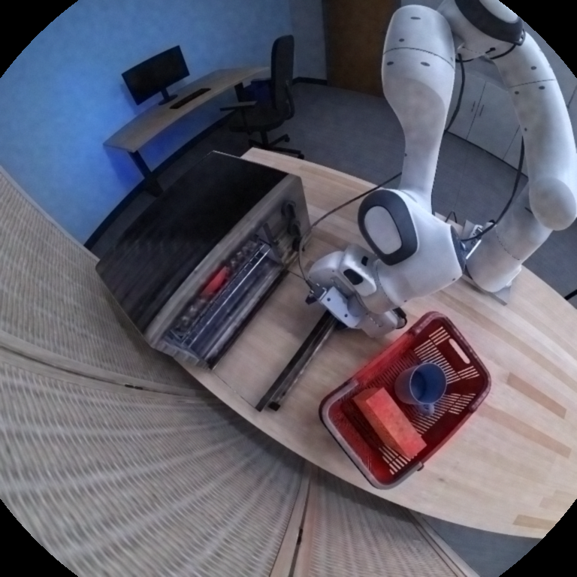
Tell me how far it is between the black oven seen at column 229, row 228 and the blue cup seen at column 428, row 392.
19.9in.
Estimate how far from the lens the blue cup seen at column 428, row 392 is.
16.6in.
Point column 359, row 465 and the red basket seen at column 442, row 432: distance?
6.3in.
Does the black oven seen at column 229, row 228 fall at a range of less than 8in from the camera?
Nope.
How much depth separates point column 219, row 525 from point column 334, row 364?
12.0in.
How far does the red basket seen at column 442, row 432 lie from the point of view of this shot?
12.4in.
